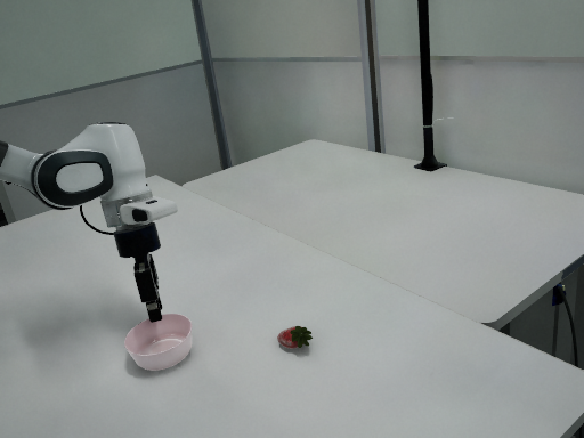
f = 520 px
(1) How far into the scene is the pink bowl at (175, 334), counting from the camera? Write numbers in words.
Solution: nine hundred eighty-three millimetres
(2) Estimate how far from the lens the red strawberry at (298, 337) is. Write numbers in words.
Solution: eight hundred eighty-four millimetres
(3) What distance separates the spot at pixel (6, 126) from the camera? Write numbers in words.
Solution: two thousand sixty-four millimetres
(4) Depth of the spot at pixel (107, 79) from the viewer? Write numbers in words.
Solution: two thousand two hundred thirty-five millimetres
(5) Estimate the distance from the camera to the spot at pixel (403, 196). Write numbers in words.
Solution: one thousand four hundred thirty-eight millimetres
(6) Depth of the spot at pixel (209, 332) from the viewer? Write numbers in words.
Solution: nine hundred eighty-six millimetres
